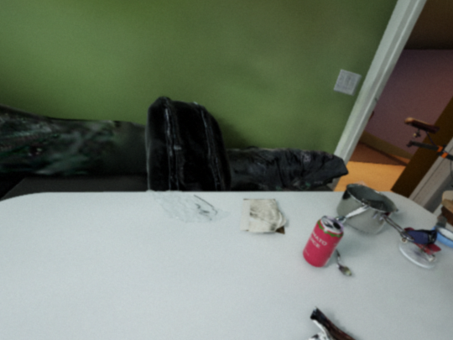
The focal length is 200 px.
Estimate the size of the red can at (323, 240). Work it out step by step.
Real size ~ 13.0 cm
Endpoints: (312, 265), (335, 218)
Apparent size = sqrt((335 - 312)**2 + (265 - 218)**2) = 52 px
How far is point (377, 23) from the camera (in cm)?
117.0
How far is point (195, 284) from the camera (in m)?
0.398
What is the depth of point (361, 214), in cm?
65.7
